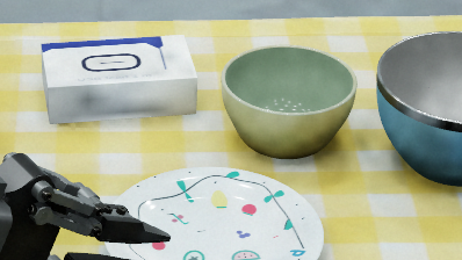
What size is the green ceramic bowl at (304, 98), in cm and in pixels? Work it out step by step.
Actual span ~ 8.9 cm
Edges: (222, 101), (354, 101)
Span in the image = 354 - 222 = 132 px
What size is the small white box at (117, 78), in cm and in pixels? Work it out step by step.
Actual span ~ 11.1 cm
Edges: (43, 84), (195, 73)
Span in the image = sqrt((195 - 43)**2 + (84 - 73)**2) = 152 px
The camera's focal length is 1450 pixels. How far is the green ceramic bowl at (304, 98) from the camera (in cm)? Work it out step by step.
Distance = focal length * actual span / span in the image = 1450 * 8.9 / 132 = 97.8 cm
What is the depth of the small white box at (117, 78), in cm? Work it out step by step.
Distance = focal length * actual span / span in the image = 1450 * 11.1 / 152 = 105.9 cm
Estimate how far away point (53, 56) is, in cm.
106.9
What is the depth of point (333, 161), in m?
1.018
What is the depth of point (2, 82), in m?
1.099
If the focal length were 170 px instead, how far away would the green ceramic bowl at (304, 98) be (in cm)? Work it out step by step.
Distance = focal length * actual span / span in the image = 170 * 8.9 / 132 = 11.5 cm
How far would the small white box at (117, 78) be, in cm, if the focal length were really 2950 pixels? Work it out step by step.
Distance = focal length * actual span / span in the image = 2950 * 11.1 / 152 = 215.4 cm
